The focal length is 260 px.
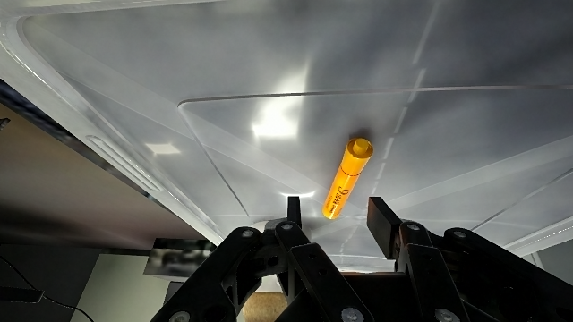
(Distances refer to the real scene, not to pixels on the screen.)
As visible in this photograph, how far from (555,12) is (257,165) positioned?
0.619 ft

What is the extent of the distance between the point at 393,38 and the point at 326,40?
0.030m

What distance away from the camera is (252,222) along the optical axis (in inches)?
13.58

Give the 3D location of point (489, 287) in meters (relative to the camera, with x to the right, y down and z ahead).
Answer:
(0.086, 0.054, 0.108)

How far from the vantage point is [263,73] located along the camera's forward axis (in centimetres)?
13.7

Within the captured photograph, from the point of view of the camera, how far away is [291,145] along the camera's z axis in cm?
19.4

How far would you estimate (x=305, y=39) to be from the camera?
0.117 metres

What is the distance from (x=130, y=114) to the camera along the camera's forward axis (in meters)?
0.169

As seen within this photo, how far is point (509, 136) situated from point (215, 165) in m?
0.217

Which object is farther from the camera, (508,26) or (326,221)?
(326,221)

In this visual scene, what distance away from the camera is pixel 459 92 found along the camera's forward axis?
0.462 ft

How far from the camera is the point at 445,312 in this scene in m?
0.070

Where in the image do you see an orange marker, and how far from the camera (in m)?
(340,184), 0.209 m

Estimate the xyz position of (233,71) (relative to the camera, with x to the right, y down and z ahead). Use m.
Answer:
(-0.028, -0.048, 0.136)

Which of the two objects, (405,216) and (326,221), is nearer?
(405,216)

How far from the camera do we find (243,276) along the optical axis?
11.6cm

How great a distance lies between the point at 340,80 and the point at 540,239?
1.065ft

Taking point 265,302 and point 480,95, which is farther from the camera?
point 265,302
